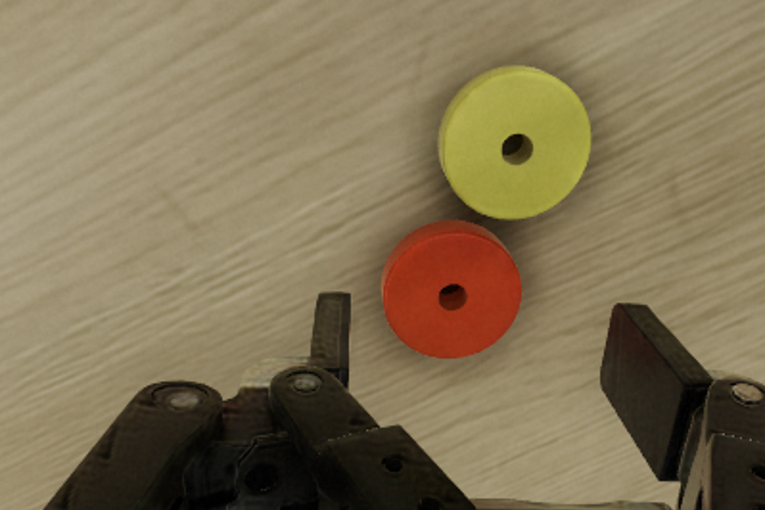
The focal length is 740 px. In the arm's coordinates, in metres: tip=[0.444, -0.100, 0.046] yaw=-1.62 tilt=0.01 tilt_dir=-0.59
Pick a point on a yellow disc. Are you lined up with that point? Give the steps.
Yellow disc: at (539, 179)
Spot straight below the gripper: (455, 275)
Error right in the picture ≈ 0.017 m
Error up in the picture ≈ 0.031 m
Picture right, in the arm's axes = (cos(yaw), sin(yaw)) = (cos(-1.62), sin(-1.62)) = (-0.049, -0.999)
Picture up, in the arm's axes = (-sin(yaw), cos(yaw)) = (0.999, -0.049)
Move = error right × picture right + error up × picture up = 0.017 × (-0.049, -0.999) + 0.031 × (0.999, -0.049) = (0.030, -0.019) m
Target = tip + move = (0.444, -0.100) + (0.030, -0.019) = (0.474, -0.119) m
Distance to move = √(0.030² + (-0.019)²) = 0.036 m
Lined up (within 0.02 m)? 0.036 ≥ 0.02, so no
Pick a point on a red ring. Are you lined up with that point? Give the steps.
Red ring: at (495, 271)
Spot straight below the gripper: (455, 275)
Error right in the picture ≈ 0.009 m
Error up in the picture ≈ 0.006 m
Picture right, in the arm's axes = (cos(yaw), sin(yaw)) = (cos(-1.62), sin(-1.62)) = (-0.049, -0.999)
Picture up, in the arm's axes = (-sin(yaw), cos(yaw)) = (0.999, -0.049)
Move = error right × picture right + error up × picture up = 0.009 × (-0.049, -0.999) + 0.006 × (0.999, -0.049) = (0.006, -0.009) m
Target = tip + move = (0.444, -0.100) + (0.006, -0.009) = (0.450, -0.109) m
Distance to move = √(0.006² + (-0.009)²) = 0.011 m
Lined up (within 0.02 m)? 0.011 < 0.02, so yes
